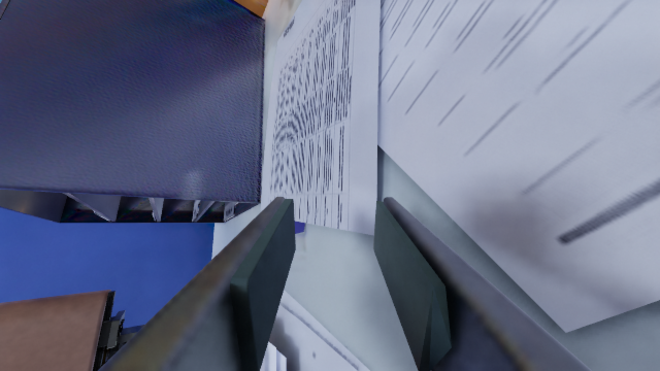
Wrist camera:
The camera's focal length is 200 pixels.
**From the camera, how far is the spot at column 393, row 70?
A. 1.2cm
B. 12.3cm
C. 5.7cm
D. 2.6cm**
B. 12.3cm

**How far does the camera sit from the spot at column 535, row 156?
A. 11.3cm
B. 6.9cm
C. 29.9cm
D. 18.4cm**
B. 6.9cm

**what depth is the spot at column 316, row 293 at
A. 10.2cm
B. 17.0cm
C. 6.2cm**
B. 17.0cm

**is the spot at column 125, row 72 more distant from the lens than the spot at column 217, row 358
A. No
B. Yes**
B. Yes

